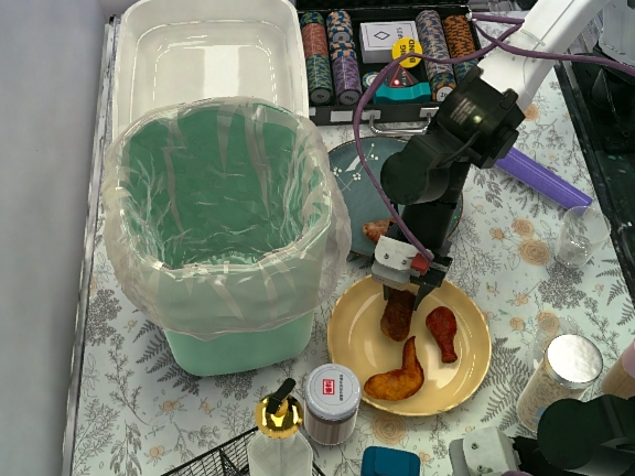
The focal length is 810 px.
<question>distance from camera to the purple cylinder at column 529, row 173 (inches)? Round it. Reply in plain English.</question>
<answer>The purple cylinder at column 529, row 173 sits about 45 inches away.</answer>
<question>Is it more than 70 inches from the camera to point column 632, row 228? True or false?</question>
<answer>false</answer>
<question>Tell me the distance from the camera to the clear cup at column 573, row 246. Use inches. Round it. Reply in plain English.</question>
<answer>41 inches.</answer>
